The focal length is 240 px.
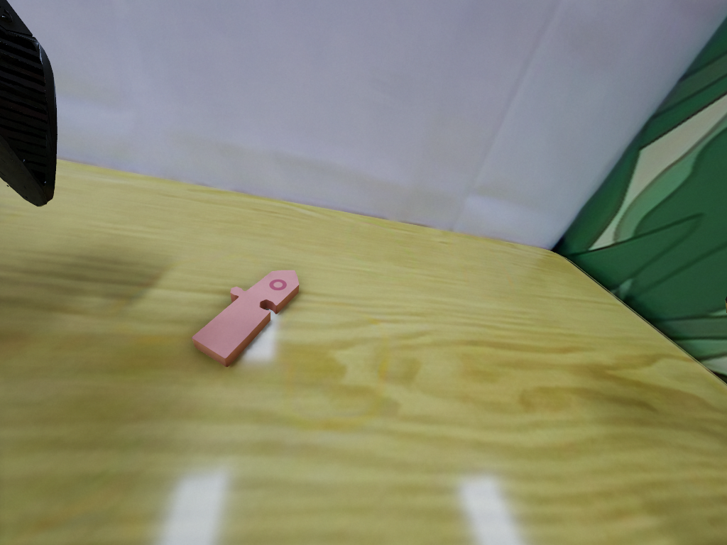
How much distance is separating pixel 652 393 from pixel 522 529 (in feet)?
0.493

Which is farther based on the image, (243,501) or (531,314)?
(531,314)

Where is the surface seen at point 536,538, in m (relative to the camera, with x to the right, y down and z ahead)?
(0.063, 0.097, 0.088)

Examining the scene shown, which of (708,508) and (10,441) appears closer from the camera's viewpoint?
(10,441)

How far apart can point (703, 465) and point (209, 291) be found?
0.933 ft

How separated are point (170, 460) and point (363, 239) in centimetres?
18.7

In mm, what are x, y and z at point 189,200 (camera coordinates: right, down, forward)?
(-153, -63, 210)

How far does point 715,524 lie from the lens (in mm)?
105

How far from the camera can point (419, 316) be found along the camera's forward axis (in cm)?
16.4

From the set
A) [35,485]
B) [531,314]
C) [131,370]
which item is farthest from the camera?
[531,314]

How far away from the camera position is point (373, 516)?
82 mm

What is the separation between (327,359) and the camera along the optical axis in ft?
0.405

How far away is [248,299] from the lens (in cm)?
13.2

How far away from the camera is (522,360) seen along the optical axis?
154 millimetres

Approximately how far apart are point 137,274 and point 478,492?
20.0cm

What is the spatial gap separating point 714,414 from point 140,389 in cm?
32.8

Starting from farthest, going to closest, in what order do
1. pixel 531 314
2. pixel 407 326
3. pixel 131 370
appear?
pixel 531 314
pixel 407 326
pixel 131 370

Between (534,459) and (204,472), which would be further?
(534,459)

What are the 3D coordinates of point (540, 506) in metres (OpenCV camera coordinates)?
(0.071, 0.093, 0.095)

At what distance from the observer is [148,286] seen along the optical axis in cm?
13.2

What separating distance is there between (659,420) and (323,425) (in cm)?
20.0

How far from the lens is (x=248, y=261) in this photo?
167 mm

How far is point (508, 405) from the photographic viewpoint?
12.7 centimetres
